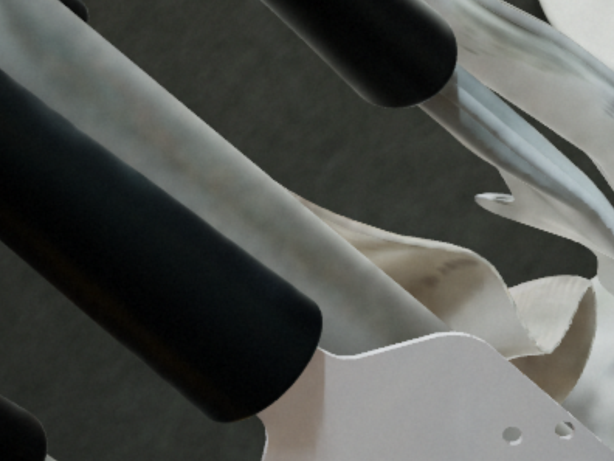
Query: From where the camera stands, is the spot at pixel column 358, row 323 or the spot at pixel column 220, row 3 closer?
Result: the spot at pixel column 358, row 323
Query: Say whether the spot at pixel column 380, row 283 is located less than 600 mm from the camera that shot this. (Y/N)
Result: Y
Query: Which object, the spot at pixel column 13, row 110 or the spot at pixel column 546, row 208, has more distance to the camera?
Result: the spot at pixel column 546, row 208
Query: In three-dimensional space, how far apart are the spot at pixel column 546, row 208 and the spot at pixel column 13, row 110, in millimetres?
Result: roughly 82 mm
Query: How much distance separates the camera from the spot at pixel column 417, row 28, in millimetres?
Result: roughly 318 mm
